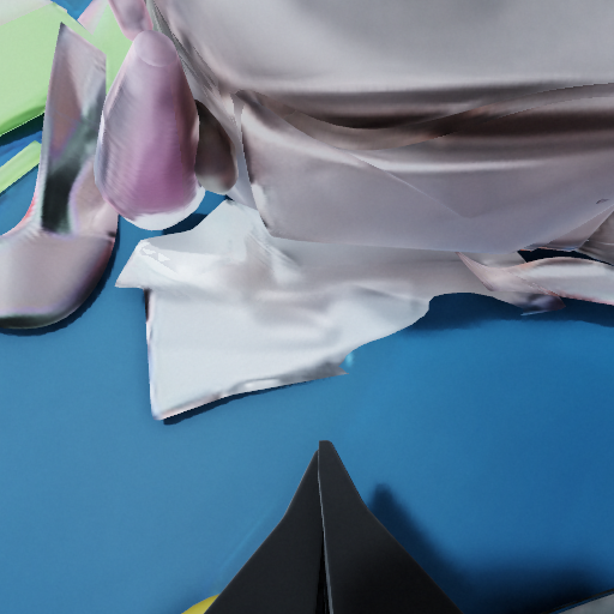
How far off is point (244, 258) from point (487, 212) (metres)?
Straight line: 0.094 m.

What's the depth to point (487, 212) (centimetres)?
12.5 cm, roughly.

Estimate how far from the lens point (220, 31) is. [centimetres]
Approximately 8.9 cm.

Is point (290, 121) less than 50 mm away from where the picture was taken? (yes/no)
no

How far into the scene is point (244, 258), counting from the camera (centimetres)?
Depth: 16.9 cm.

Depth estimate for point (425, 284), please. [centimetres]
18.8 cm or so.

